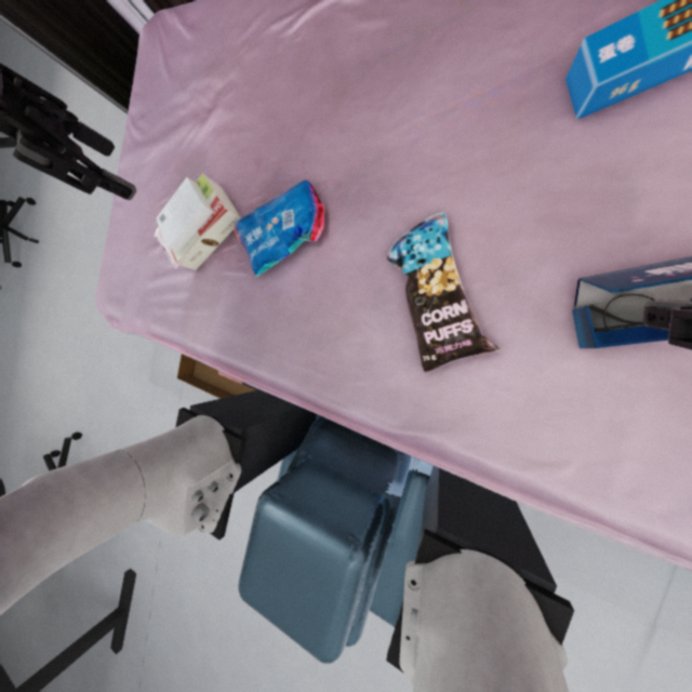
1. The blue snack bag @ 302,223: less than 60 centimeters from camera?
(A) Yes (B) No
A
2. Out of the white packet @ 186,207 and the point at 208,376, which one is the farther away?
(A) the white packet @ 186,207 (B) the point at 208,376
B
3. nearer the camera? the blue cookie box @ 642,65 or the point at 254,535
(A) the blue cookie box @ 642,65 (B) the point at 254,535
A
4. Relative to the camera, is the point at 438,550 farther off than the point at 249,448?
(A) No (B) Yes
A
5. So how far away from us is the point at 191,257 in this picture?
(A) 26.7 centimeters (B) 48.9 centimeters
B
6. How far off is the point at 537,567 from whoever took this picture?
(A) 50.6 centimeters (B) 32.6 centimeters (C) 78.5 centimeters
B
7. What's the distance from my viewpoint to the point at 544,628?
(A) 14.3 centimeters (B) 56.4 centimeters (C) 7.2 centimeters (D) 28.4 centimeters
D
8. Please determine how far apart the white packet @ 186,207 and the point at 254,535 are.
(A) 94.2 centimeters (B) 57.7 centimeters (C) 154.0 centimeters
B
